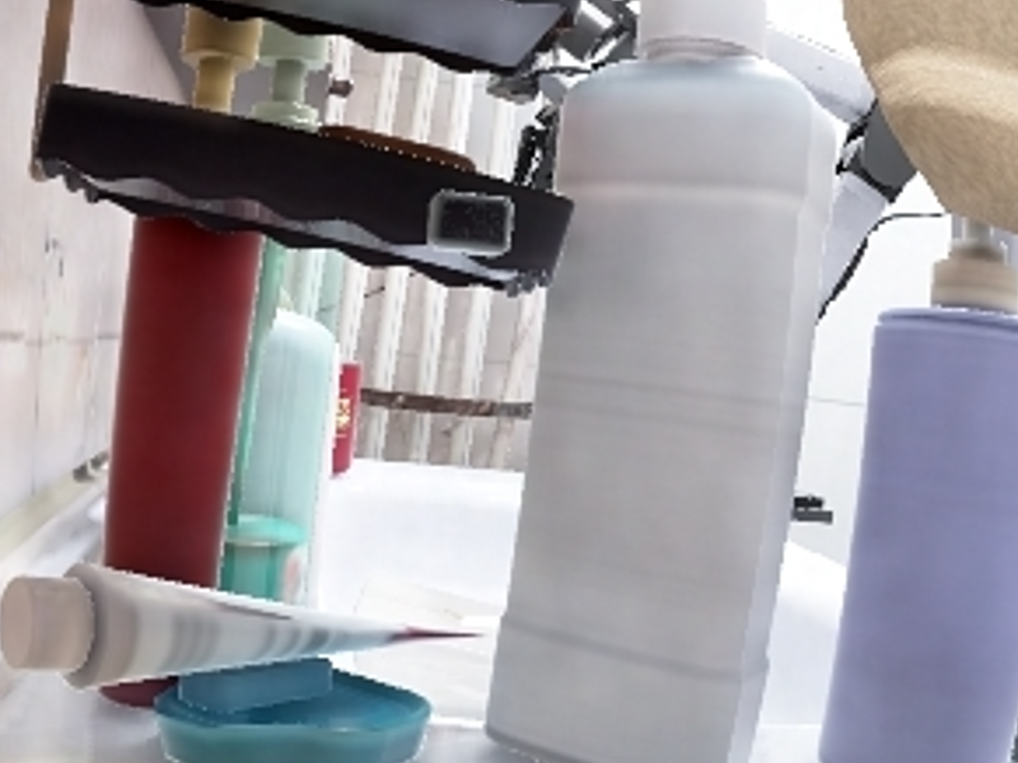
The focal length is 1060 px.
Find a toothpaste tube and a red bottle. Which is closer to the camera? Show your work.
Toothpaste tube: at (134, 621), depth ≈ 27.5 cm
Red bottle: at (197, 386), depth ≈ 32.7 cm
Depths: 27.5 < 32.7
Closer to the camera: toothpaste tube
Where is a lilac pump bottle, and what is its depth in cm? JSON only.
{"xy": [963, 663], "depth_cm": 28.8}
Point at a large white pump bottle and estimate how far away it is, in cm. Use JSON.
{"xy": [641, 320], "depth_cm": 29.5}
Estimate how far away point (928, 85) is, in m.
0.254
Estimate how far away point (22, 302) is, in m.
0.436
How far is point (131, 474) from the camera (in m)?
0.331
